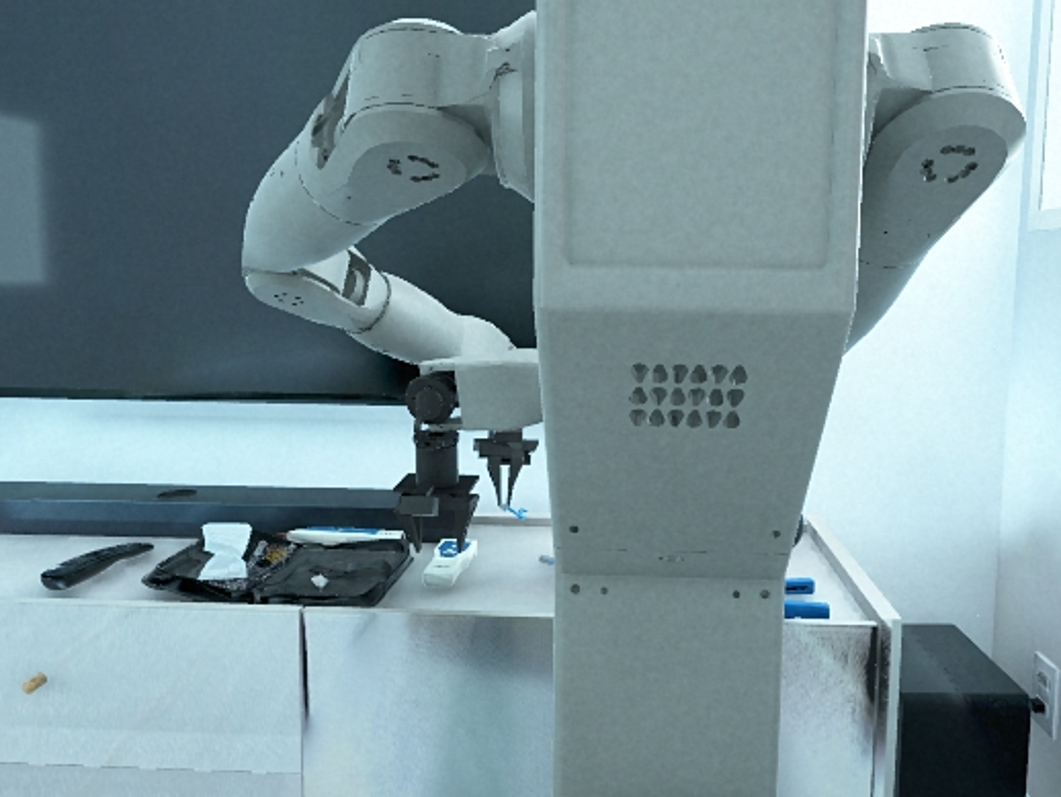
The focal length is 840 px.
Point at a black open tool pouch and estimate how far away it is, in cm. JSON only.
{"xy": [353, 574], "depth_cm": 118.2}
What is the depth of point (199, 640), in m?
1.04
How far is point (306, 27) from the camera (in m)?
1.47
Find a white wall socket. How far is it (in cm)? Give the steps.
Position in the image: (1047, 685)
Opposite edges: (1043, 731), (1048, 658)
Span in the image = √((1048 − 1043)² + (731 − 658)²) = 73 px
Physical span ≈ 12.8 cm
Distance = focal length × physical span ÷ span in the image = 840 × 12.8 ÷ 73 = 147.3 cm
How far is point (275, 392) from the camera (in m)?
1.53
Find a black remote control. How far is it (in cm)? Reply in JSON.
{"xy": [78, 564], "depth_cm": 114.2}
